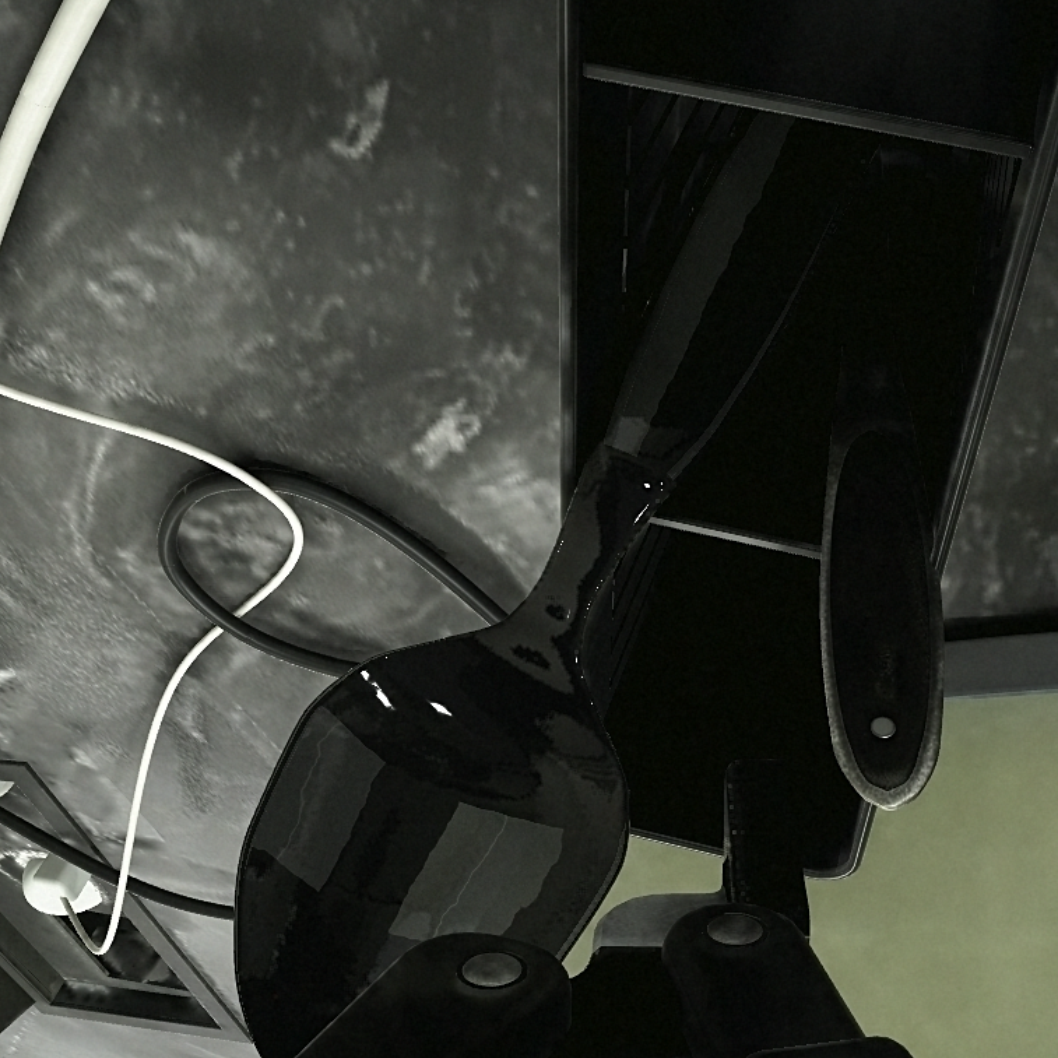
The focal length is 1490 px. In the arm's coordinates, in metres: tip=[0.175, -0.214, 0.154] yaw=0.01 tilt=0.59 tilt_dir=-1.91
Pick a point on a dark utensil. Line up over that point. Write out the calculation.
Dark utensil: pixel (886, 555)
Where the gripper would land: (1055, 85)
Gap right in the image ≈ -0.013 m
Gap up in the image ≈ -0.017 m
Image right, in the arm's axes = (cos(yaw), sin(yaw)) = (cos(0.01), sin(0.01)) = (1.000, 0.010)
Image up, in the arm's axes = (-sin(yaw), cos(yaw)) = (-0.010, 1.000)
Move = gap right * image right + gap up * image up = -0.013 * (1.000, 0.010) + (-0.017) * (-0.010, 1.000) = (-0.013, -0.017) m
New position = tip + move = (0.175, -0.214) + (-0.013, -0.017) = (0.162, -0.231) m
Length of the move = sqrt((-0.013)^2 + (-0.017)^2) = 0.021 m
Lined up already (within 0.02 m)? 0.021 >= 0.02, so no
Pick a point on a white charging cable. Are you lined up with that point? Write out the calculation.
White charging cable: pixel (193, 452)
Where the gripper would land: (1055, 85)
Gap right in the image ≈ -0.201 m
Gap up in the image ≈ -0.132 m
Image right, in the arm's axes = (cos(yaw), sin(yaw)) = (cos(0.01), sin(0.01)) = (1.000, 0.010)
Image up, in the arm's axes = (-sin(yaw), cos(yaw)) = (-0.010, 1.000)
Move = gap right * image right + gap up * image up = -0.201 * (1.000, 0.010) + (-0.132) * (-0.010, 1.000) = (-0.200, -0.134) m
New position = tip + move = (0.175, -0.214) + (-0.200, -0.134) = (-0.025, -0.348) m
Length of the move = sqrt((-0.200)^2 + (-0.134)^2) = 0.241 m
Lined up (within 0.02 m)? 0.241 >= 0.02, so no
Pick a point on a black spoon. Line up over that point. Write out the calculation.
Black spoon: pixel (467, 822)
Where the gripper would land: (1055, 85)
Gap right in the image ≈ -0.074 m
Gap up in the image ≈ -0.070 m
Image right, in the arm's axes = (cos(yaw), sin(yaw)) = (cos(0.01), sin(0.01)) = (1.000, 0.010)
Image up, in the arm's axes = (-sin(yaw), cos(yaw)) = (-0.010, 1.000)
Move = gap right * image right + gap up * image up = -0.074 * (1.000, 0.010) + (-0.070) * (-0.010, 1.000) = (-0.073, -0.071) m
New position = tip + move = (0.175, -0.214) + (-0.073, -0.071) = (0.102, -0.285) m
Length of the move = sqrt((-0.073)^2 + (-0.071)^2) = 0.102 m
Lined up already (within 0.02 m)? 0.102 >= 0.02, so no
